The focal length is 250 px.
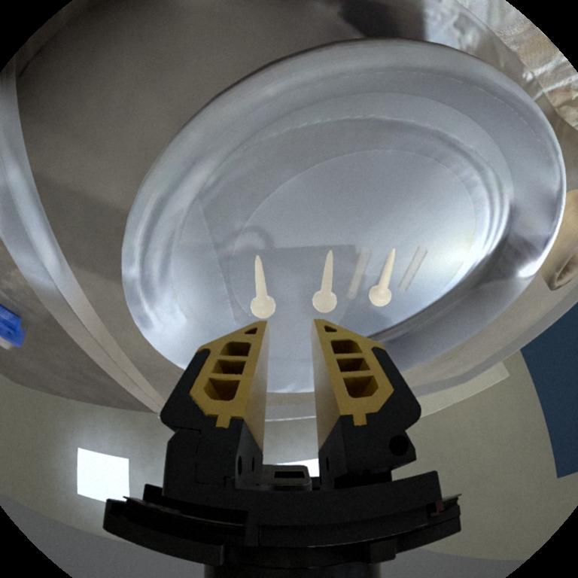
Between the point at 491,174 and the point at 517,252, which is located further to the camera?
the point at 517,252

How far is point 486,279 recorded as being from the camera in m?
0.157

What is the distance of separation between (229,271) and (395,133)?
10.8 centimetres

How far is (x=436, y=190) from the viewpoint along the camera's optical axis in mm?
107

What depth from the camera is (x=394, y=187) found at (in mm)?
106

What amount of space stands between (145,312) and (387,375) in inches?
3.96

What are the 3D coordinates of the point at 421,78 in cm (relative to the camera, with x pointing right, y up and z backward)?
(3.5, 5.5, -4.2)

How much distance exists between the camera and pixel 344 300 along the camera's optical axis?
178mm

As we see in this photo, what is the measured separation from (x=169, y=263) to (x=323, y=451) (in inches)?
4.09

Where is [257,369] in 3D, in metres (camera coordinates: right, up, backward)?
(-0.011, -0.029, -0.086)

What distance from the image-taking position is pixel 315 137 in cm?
7.9

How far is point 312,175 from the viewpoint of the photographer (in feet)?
0.323

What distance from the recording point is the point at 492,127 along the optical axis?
61mm

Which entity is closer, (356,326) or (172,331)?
(172,331)

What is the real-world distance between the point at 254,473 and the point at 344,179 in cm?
12.4

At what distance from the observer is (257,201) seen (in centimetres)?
10.3

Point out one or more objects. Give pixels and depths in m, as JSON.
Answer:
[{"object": "clear tube", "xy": [412, 272], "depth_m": 0.150}]

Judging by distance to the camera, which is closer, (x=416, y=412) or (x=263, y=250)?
(x=416, y=412)
